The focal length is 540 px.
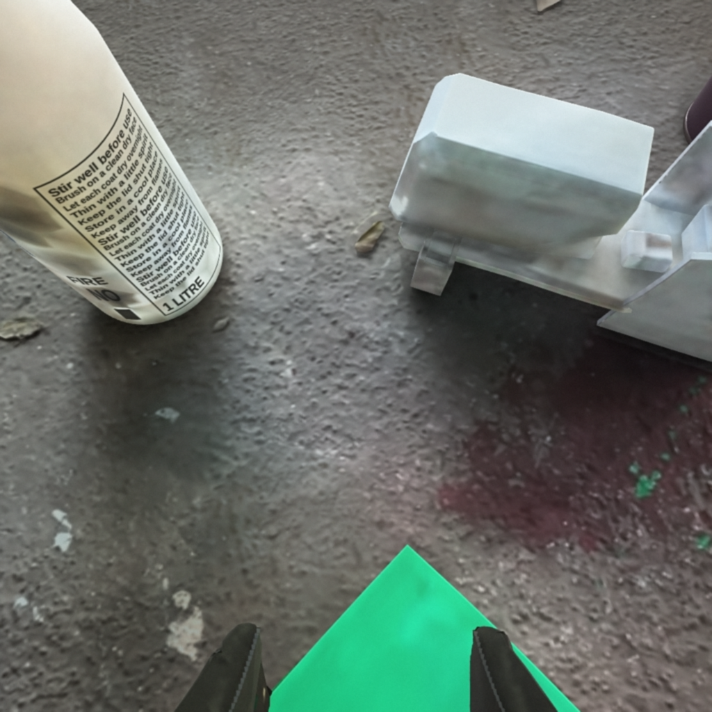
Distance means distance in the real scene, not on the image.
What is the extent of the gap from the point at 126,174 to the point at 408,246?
167 millimetres

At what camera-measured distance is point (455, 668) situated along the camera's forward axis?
156 millimetres

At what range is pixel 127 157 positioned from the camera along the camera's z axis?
0.265 meters

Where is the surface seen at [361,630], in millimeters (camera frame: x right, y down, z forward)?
(2, 82, 160)

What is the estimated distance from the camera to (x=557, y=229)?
0.300m

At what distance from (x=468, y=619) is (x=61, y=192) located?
0.246m

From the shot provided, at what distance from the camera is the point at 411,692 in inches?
6.03

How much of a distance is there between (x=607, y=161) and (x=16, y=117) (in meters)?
0.267

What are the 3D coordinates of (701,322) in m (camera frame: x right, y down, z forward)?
(0.192, -0.019, 0.299)

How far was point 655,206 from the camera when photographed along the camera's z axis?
34.1 centimetres

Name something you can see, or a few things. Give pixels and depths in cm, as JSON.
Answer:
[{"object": "white toy model", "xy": [482, 179], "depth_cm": 28.4}]

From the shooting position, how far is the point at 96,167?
0.824 feet

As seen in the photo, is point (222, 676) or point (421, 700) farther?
point (421, 700)

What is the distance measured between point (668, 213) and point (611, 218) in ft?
0.300

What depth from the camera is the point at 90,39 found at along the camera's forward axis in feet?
0.773

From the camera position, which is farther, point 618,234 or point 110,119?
point 618,234

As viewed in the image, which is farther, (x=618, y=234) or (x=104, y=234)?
(x=618, y=234)

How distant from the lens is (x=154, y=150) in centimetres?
28.6
